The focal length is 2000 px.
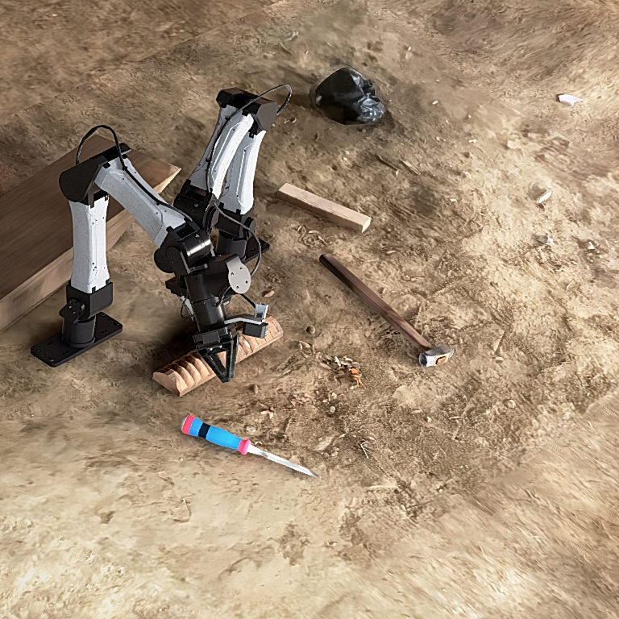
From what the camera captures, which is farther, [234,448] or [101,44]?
[101,44]

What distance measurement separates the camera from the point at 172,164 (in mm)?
4394

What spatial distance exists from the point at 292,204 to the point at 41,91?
2.296 feet

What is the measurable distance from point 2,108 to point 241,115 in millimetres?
893

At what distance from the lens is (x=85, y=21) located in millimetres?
5024

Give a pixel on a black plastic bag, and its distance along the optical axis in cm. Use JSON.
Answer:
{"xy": [333, 93], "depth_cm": 481.3}

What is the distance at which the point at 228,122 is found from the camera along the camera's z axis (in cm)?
394.6

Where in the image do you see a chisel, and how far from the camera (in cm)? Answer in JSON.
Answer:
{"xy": [233, 441], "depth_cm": 373.5}

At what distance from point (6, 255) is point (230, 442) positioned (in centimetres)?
64.9

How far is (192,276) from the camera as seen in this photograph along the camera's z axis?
3.642m

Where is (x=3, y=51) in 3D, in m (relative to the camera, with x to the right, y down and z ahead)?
(-0.741, -0.626, 4.839)

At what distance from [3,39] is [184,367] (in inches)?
53.06

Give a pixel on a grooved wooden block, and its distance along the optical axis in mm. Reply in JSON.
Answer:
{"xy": [184, 371], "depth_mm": 3889}

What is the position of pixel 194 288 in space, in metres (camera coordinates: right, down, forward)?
(-0.210, -0.038, 3.646)

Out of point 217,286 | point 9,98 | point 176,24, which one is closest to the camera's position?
point 217,286

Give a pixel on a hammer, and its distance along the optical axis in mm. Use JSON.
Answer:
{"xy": [344, 274], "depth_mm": 4245}

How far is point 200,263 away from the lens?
364.2 cm

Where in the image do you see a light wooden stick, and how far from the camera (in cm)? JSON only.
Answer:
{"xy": [293, 195], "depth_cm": 446.9}

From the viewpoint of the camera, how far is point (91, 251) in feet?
12.443

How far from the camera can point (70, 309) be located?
3864mm

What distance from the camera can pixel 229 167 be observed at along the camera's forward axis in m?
4.101

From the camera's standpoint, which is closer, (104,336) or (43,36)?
(104,336)
